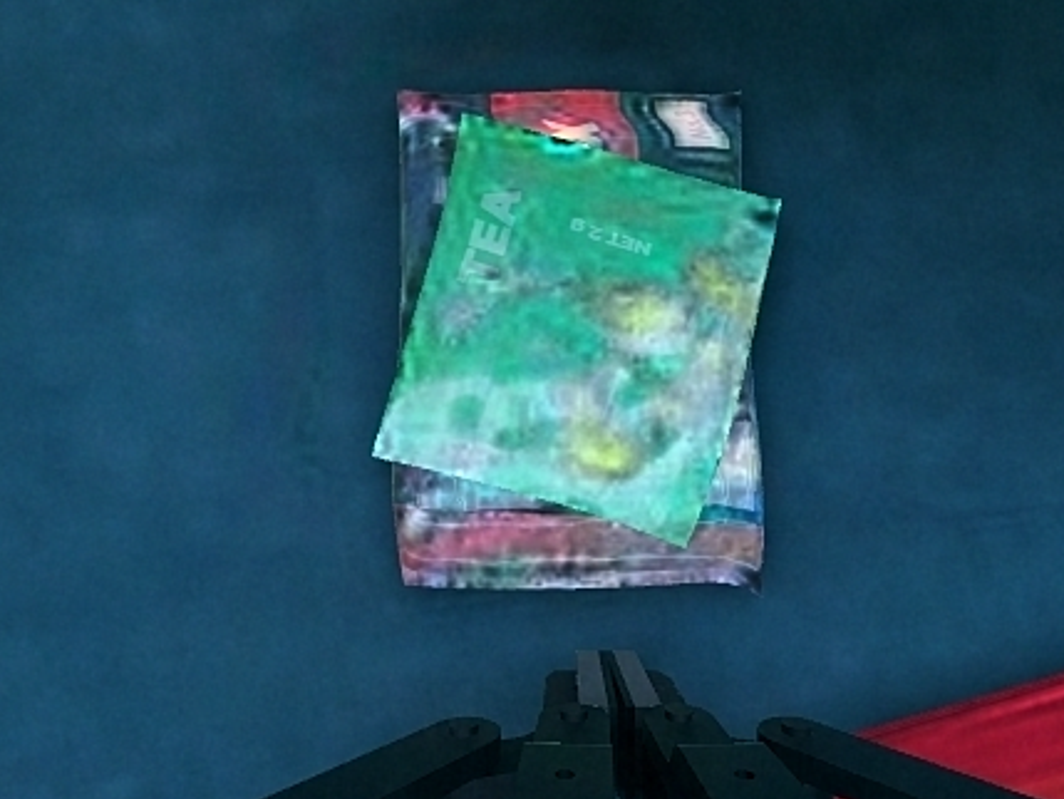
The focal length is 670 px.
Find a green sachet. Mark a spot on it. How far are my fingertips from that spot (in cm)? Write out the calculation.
Where the fingertips would meet: pixel (606, 704), depth ≈ 15.1 cm
Green sachet: pixel (628, 400), depth ≈ 17.7 cm
Ahead = object depth − fingertip depth = 17.7 − 15.1 = 2.6 cm
Right of the fingertips ≈ 0.8 cm
Down from the fingertips ≈ -7.2 cm
Straight-line distance = √(ahead² + right² + down²) = √(2.6² + 0.8² + (-7.2)²) = 7.7 cm
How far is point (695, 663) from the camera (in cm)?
19.3
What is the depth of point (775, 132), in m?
0.20
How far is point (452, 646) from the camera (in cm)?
19.4
